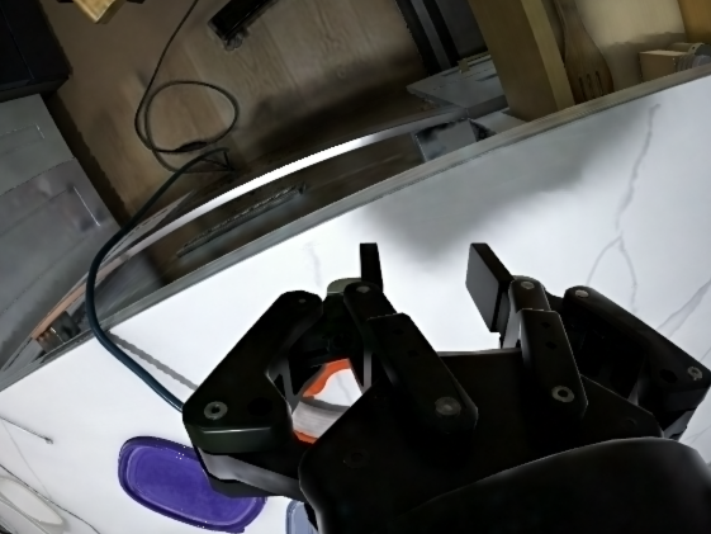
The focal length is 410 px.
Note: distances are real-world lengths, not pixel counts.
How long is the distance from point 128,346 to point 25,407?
214 millimetres

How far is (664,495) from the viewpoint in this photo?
0.104 feet

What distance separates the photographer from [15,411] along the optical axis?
341mm

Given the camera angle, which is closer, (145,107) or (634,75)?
(634,75)

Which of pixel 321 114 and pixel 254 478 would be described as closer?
pixel 254 478

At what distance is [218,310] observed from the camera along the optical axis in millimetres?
276

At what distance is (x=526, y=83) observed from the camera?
1.074ft

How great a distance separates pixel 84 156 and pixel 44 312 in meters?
0.619

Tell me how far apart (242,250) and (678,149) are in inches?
12.77

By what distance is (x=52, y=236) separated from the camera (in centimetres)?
81.0

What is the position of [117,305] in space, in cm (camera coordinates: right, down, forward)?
(-29.2, 4.5, 44.0)

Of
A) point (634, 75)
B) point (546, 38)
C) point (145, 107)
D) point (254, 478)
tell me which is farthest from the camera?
point (145, 107)

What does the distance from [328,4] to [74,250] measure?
0.911 m

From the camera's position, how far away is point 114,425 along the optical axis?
0.340 m

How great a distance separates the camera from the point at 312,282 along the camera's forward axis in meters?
0.267

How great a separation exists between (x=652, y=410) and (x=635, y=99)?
22.1cm

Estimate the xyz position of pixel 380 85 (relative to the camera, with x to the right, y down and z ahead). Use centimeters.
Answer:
(6.6, -49.4, 103.7)

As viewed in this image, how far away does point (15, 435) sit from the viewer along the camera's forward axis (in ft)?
1.195

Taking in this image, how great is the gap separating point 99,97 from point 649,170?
133.5 centimetres

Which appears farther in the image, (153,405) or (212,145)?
(212,145)

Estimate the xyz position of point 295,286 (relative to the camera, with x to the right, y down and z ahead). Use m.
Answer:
(-0.039, 0.012, 0.268)

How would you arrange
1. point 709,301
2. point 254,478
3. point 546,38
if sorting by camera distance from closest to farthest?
point 254,478, point 546,38, point 709,301

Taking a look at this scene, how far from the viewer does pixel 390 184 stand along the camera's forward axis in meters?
0.252
